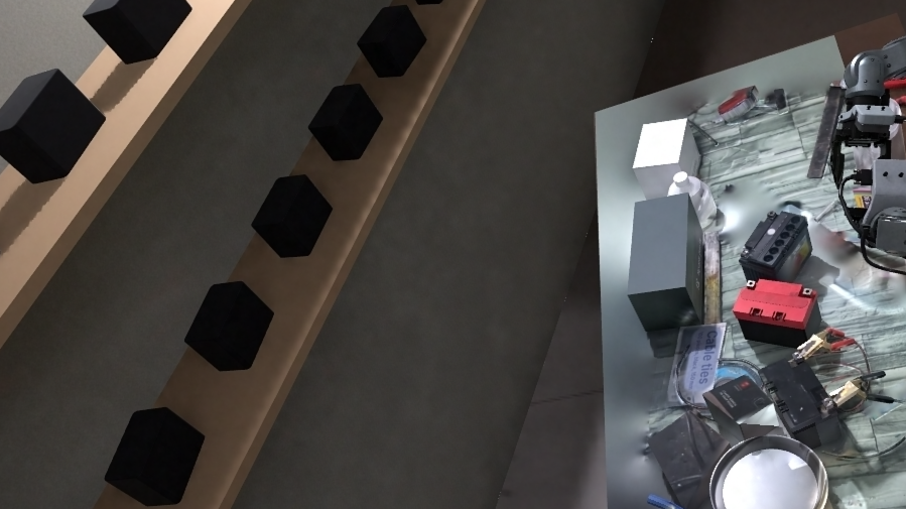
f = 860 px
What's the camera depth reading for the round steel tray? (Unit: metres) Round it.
That's 1.2 m.
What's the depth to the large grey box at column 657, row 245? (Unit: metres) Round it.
1.5 m or so.
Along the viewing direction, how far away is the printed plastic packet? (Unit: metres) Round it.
Somewhere near 1.4 m.
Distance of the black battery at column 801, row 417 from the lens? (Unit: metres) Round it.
That's 1.2 m.
